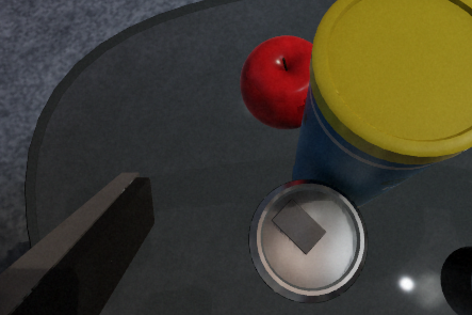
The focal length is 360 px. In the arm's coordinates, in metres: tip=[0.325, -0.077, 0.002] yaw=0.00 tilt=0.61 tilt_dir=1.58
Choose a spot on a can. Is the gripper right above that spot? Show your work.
Can: at (318, 264)
Going straight down, the gripper lands at: (302, 226)
Error right in the picture ≈ 0.007 m
Error up in the picture ≈ -0.016 m
Picture right, in the arm's axes = (cos(yaw), sin(yaw)) = (cos(0.00), sin(0.00)) = (1.000, 0.000)
Picture up, in the arm's axes = (-sin(yaw), cos(yaw)) = (0.000, 1.000)
Move = error right × picture right + error up × picture up = 0.007 × (1.000, 0.000) + (-0.016) × (0.000, 1.000) = (0.007, -0.016) m
Target = tip + move = (0.325, -0.077) + (0.007, -0.016) = (0.332, -0.093) m
Length of the move = √(0.007² + (-0.016)²) = 0.017 m
Lined up (within 0.02 m)? 0.017 < 0.02, so yes
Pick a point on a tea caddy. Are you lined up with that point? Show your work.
Tea caddy: at (435, 61)
Going straight down, the gripper lands at: (302, 226)
Error right in the picture ≈ 0.042 m
Error up in the picture ≈ 0.050 m
Picture right, in the arm's axes = (cos(yaw), sin(yaw)) = (cos(0.00), sin(0.00)) = (1.000, 0.000)
Picture up, in the arm's axes = (-sin(yaw), cos(yaw)) = (0.000, 1.000)
Move = error right × picture right + error up × picture up = 0.042 × (1.000, 0.000) + 0.050 × (0.000, 1.000) = (0.042, 0.050) m
Target = tip + move = (0.325, -0.077) + (0.042, 0.050) = (0.367, -0.027) m
Length of the move = √(0.042² + 0.050²) = 0.065 m
Lined up (within 0.02 m)? 0.065 ≥ 0.02, so no
